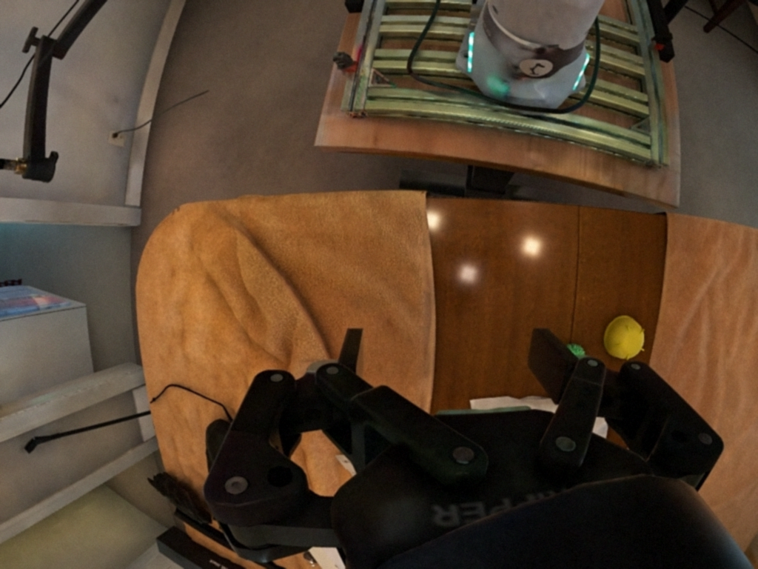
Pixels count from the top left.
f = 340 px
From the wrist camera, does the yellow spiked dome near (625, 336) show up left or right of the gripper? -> For the yellow spiked dome near (625, 336), it's right.
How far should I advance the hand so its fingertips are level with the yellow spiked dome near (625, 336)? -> Looks like 17.3cm.
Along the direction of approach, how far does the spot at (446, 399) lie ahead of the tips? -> Still 23.2cm.
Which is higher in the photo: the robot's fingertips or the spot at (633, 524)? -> The robot's fingertips are higher in the photo.
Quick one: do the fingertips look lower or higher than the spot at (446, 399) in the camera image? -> In the camera image, the fingertips appear higher than the spot at (446, 399).
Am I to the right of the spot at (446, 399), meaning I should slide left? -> No
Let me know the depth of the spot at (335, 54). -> Maybe 39.0cm.
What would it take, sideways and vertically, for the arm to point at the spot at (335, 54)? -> Approximately 10.3cm left and 27.2cm up.
